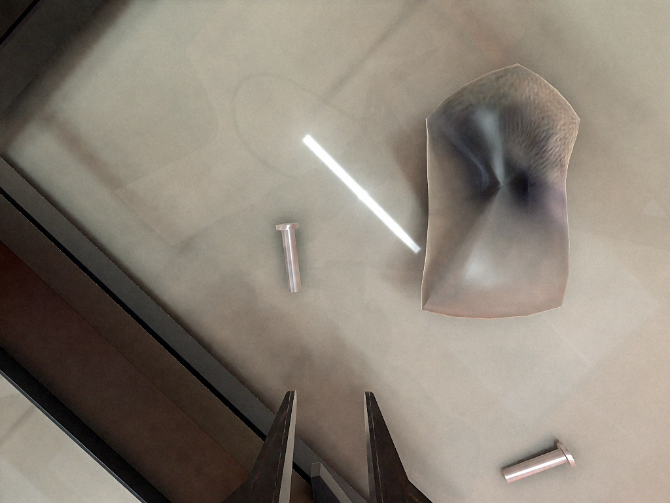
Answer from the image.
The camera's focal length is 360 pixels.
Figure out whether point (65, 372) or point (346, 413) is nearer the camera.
point (65, 372)
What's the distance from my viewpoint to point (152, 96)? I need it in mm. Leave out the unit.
156
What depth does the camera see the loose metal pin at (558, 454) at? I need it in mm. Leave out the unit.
160
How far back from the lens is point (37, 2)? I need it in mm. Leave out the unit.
126
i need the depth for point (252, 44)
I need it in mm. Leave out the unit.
153
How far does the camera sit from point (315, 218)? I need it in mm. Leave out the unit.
159
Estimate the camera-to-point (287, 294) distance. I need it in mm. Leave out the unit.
162
